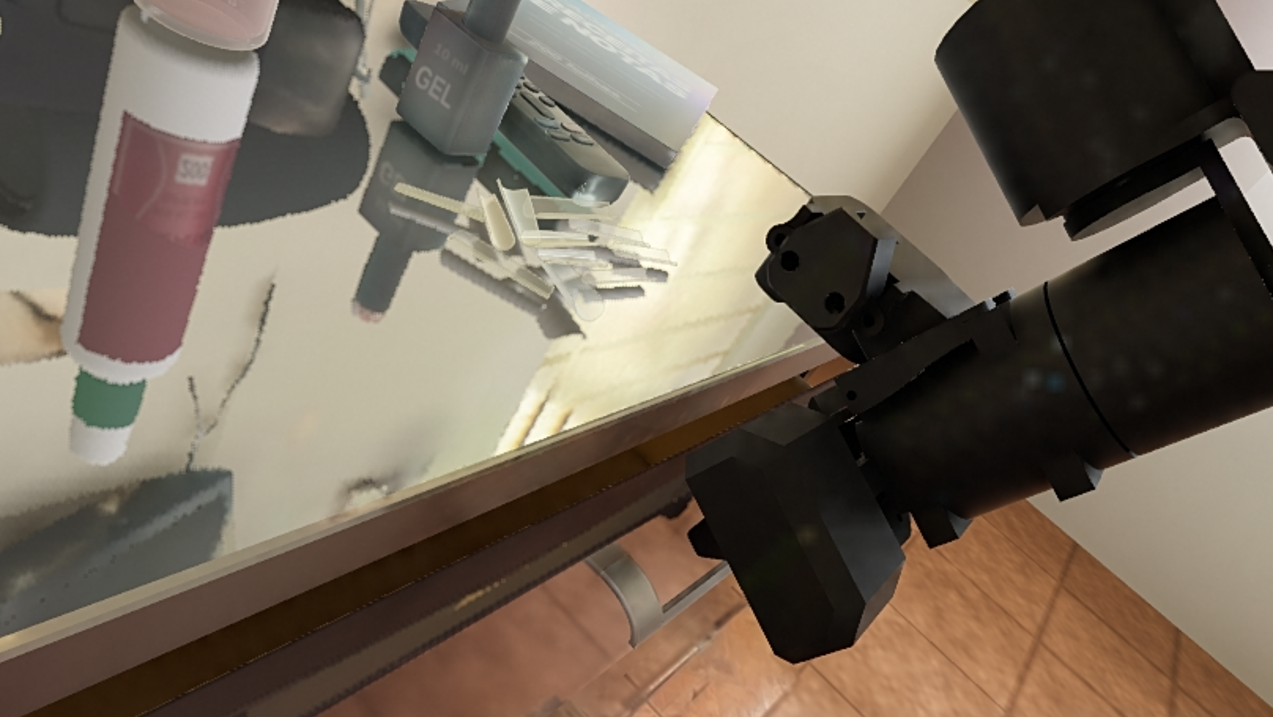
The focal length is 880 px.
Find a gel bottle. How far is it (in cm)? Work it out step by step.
Pixel: (470, 96)
Opposite edges: (431, 144), (479, 36)
Apparent span = √((479 − 431)² + (144 − 36)²) = 118 px
Physical span ≈ 4.5 cm
Distance = focal length × physical span / apparent span = 880 × 4.5 / 118 = 33.6 cm
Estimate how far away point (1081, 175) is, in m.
0.227
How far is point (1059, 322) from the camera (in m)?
0.238
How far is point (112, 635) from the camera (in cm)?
15.2
